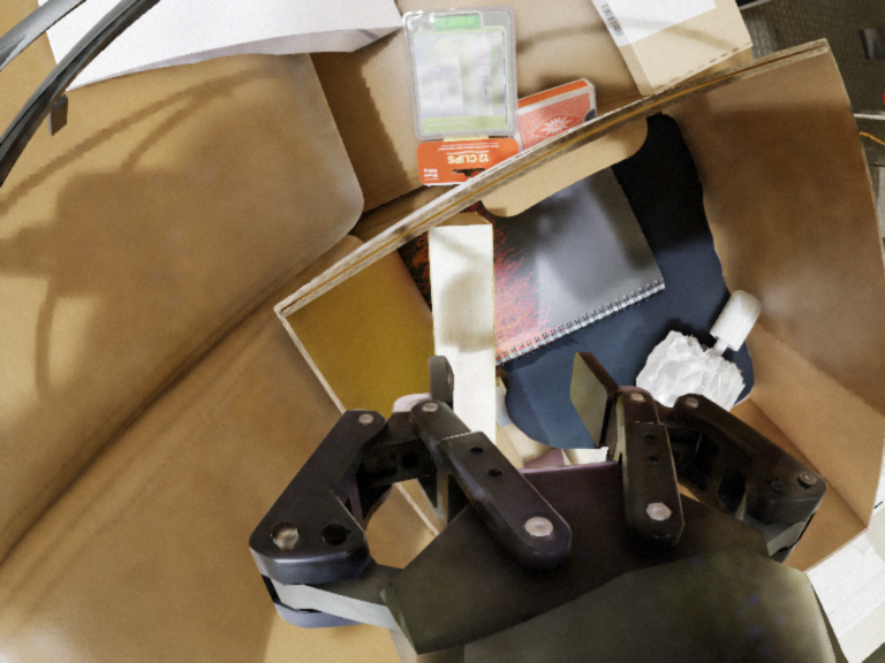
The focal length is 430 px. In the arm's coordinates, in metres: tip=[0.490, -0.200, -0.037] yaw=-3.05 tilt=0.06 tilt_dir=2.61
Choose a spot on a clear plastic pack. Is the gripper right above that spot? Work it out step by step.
Clear plastic pack: at (471, 89)
Where the gripper would land: (494, 339)
Gap right in the picture ≈ 0.017 m (measured in the arm's xy plane; from this camera angle, the point appears left of the landing spot)
Gap up in the picture ≈ 0.150 m
Picture right, in the arm's axes = (cos(yaw), sin(yaw)) = (cos(-3.05), sin(-3.05)) = (-0.996, -0.091)
Picture up, in the arm's axes = (-sin(yaw), cos(yaw)) = (0.091, -0.996)
Move = gap right * picture right + gap up * picture up = 0.017 * (-0.996, -0.091) + 0.150 * (0.091, -0.996) = (-0.003, -0.151) m
New position = tip + move = (0.490, -0.200) + (-0.003, -0.151) = (0.487, -0.351) m
Distance to move = sqrt((-0.003)^2 + (-0.151)^2) = 0.151 m
Lined up (within 0.02 m)? 0.151 >= 0.02, so no
